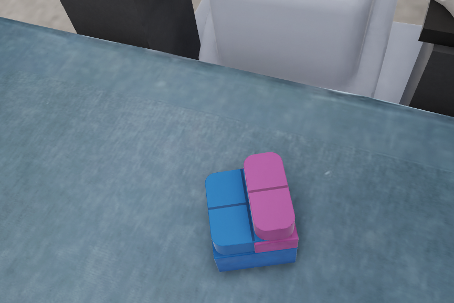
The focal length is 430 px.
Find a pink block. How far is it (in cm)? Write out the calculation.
Location: (267, 181)
Edges: (262, 152), (277, 249)
Apparent span = √((277 - 262)² + (249 - 152)²) = 98 px
True span ≈ 7.0 cm
Depth = focal length · true span / apparent span = 430 · 7.0 / 98 = 30.7 cm
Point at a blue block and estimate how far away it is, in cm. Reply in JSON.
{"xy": [226, 200], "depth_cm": 32.5}
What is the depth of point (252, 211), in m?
0.297
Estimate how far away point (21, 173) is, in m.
0.442
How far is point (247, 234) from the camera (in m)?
0.308
